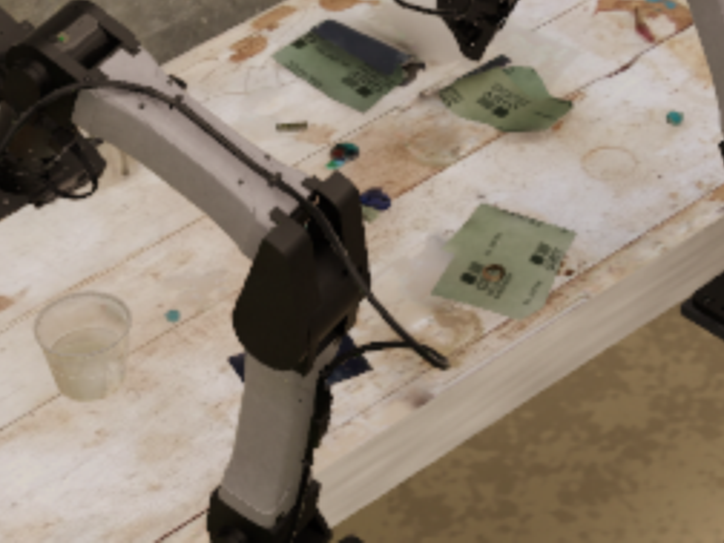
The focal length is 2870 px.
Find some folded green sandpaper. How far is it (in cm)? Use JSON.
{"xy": [363, 64], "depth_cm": 298.4}
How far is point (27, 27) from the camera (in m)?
2.163
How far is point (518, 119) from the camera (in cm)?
288.6
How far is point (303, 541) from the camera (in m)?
2.320
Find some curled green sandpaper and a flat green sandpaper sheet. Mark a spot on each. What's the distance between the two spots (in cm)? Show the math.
Curled green sandpaper: at (461, 96), depth: about 291.3 cm
Flat green sandpaper sheet: at (492, 234), depth: about 275.2 cm
Difference across the image: about 13.6 cm
Depth difference = 291.3 - 275.2 = 16.1 cm
Total distance = sqrt(difference across the image^2 + depth difference^2) = sqrt(13.6^2 + 16.1^2) = 21.1 cm
